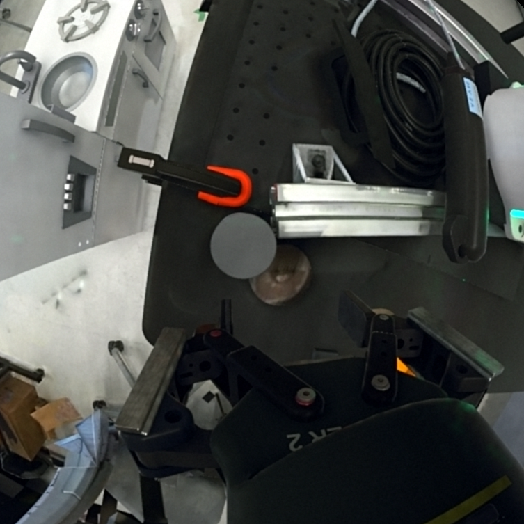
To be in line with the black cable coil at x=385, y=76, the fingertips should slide 0.104 m to the right.
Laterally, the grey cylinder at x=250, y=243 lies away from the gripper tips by 0.022 m to the left.
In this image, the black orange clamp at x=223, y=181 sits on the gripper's left.
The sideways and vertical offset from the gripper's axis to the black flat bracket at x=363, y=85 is 0.066 m to the right and 0.159 m up.
